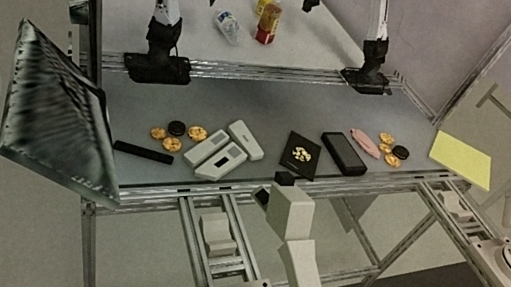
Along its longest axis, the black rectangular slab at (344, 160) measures 16 centimeters.
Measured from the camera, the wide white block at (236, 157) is 98 centimeters away.
